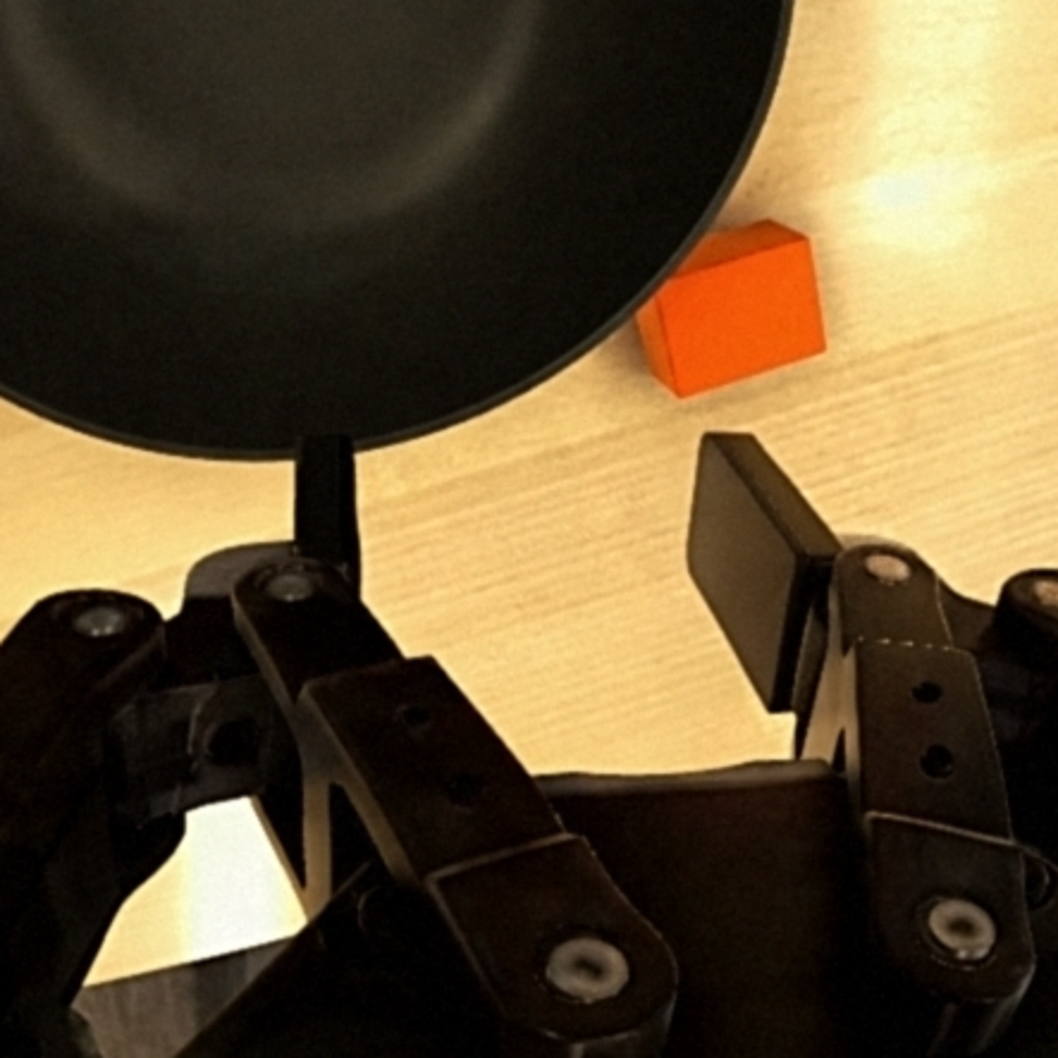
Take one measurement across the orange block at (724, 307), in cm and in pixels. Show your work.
Actual size ≈ 4.1 cm
Edges: (642, 334), (816, 278)
Size in pixels = √((816 − 642)² + (334 − 278)²) = 183 px
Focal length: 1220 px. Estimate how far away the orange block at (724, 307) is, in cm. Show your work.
Depth = focal length × actual size / size in pixels = 1220 × 4.1 / 183 = 27.3 cm
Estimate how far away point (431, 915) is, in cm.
7.8
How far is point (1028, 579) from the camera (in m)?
0.124
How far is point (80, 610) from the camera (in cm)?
11.0
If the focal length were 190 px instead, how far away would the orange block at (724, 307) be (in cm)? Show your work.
Depth = focal length × actual size / size in pixels = 190 × 4.1 / 183 = 4.3 cm
